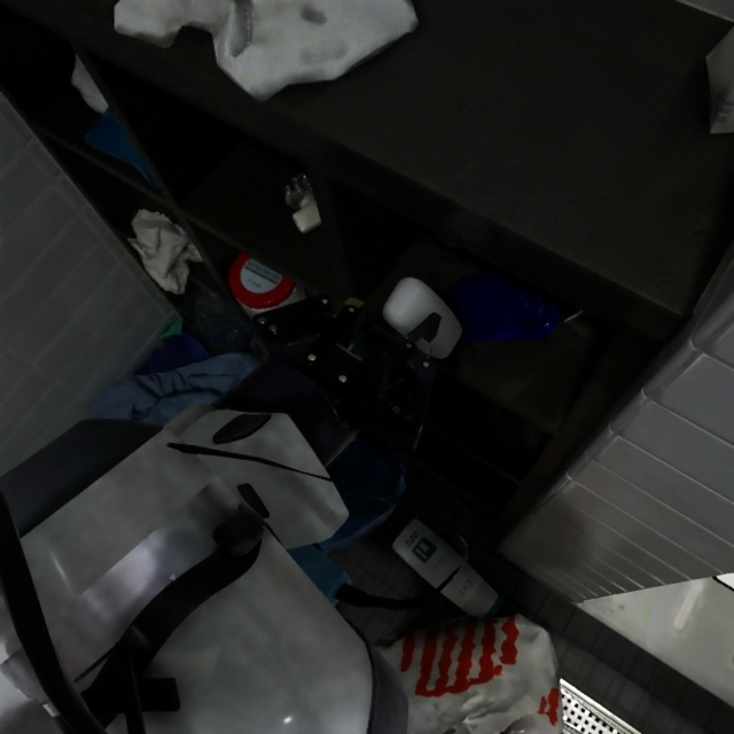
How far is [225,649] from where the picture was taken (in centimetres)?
21.5

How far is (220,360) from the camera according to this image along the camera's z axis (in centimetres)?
130.3

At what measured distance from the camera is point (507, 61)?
43.8 cm

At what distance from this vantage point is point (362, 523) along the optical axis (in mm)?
1111

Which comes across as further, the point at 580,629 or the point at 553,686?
the point at 580,629

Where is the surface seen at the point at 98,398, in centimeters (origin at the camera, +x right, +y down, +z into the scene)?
(-51.2, 6.0, 127.0)

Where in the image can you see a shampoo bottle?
(430, 546)

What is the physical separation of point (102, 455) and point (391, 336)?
1.616ft

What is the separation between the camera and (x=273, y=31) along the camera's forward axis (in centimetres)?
43.6

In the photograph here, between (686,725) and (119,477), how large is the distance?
1178 millimetres

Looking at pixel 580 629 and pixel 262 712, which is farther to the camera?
pixel 580 629

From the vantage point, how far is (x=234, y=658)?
215mm

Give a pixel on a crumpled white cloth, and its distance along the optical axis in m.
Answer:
(153, 244), 1.009 m

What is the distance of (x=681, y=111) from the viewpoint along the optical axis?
41.1cm

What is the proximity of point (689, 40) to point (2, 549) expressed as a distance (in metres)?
0.484

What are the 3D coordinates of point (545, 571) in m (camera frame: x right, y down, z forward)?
(0.285, 0.327, 1.067)

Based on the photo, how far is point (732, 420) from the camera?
0.352 m

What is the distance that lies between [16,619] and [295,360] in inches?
12.36

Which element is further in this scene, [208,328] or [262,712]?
[208,328]
